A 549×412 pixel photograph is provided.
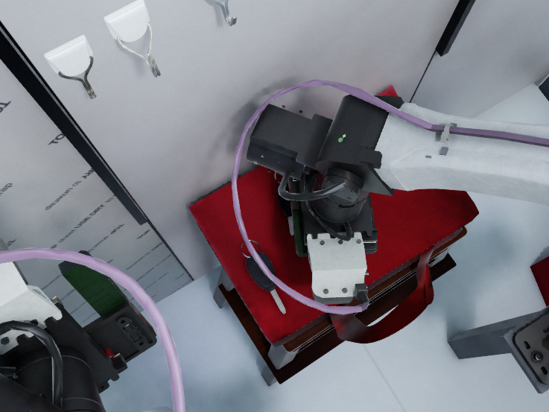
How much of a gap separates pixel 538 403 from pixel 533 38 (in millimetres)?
736

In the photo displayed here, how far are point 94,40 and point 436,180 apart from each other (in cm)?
28.2

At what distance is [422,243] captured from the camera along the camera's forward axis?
853mm

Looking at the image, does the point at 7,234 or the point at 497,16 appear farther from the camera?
the point at 497,16

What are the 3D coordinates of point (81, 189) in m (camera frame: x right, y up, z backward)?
(-0.188, 0.016, -0.653)

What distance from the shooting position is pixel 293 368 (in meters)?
1.13

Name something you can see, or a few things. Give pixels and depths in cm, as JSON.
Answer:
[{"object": "white wall hook", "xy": [129, 23], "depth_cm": 44.1}]

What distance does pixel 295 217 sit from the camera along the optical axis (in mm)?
752

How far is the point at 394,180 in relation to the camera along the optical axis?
0.56 m

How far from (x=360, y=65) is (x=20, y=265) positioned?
17.55 inches

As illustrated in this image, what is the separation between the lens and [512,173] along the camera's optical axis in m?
0.48

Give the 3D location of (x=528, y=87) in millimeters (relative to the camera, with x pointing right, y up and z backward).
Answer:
(586, 273, -1549)

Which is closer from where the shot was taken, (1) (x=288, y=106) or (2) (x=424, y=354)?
(1) (x=288, y=106)

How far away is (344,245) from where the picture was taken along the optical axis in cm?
71.9

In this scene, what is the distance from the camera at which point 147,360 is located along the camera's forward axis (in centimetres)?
138.9

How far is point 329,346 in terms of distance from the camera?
3.746ft

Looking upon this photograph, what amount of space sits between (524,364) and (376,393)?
0.59 metres

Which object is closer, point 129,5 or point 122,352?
point 129,5
